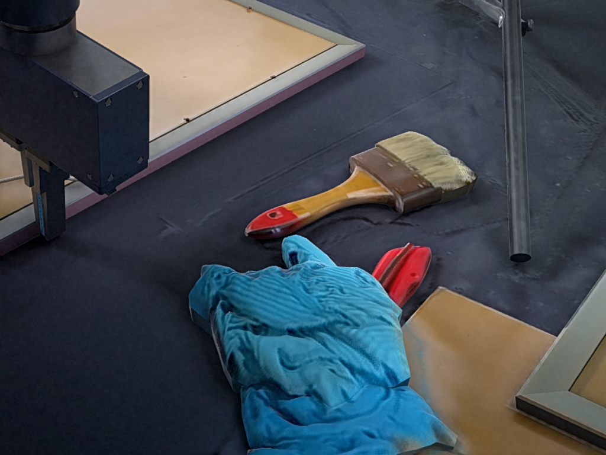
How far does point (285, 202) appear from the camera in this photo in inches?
32.47

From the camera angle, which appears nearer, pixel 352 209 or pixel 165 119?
pixel 352 209

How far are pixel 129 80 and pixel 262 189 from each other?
0.232 meters

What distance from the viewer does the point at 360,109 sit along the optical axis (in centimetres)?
95.3

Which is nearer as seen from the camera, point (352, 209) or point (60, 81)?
point (60, 81)

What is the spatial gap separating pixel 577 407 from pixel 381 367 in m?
0.123

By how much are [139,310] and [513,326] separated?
0.258 metres

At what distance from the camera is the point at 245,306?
66.8 centimetres

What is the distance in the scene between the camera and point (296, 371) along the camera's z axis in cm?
63.4

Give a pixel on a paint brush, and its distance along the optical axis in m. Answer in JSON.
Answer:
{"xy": [397, 176], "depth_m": 0.831}

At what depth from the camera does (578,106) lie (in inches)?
38.70

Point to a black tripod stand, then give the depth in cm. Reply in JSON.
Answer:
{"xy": [515, 118], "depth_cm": 81.6}

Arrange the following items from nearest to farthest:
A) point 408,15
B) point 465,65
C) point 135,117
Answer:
point 135,117
point 465,65
point 408,15

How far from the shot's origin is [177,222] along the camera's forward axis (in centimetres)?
79.4

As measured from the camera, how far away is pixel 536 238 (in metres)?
0.806

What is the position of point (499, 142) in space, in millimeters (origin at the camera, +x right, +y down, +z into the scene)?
(174, -75, 920)

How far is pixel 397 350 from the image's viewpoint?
25.70 inches

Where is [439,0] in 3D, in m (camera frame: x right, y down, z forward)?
(0.153, -0.254, 1.164)

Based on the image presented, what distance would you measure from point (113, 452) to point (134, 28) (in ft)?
1.755

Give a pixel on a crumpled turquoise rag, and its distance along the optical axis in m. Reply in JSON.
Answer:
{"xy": [300, 340], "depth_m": 0.647}
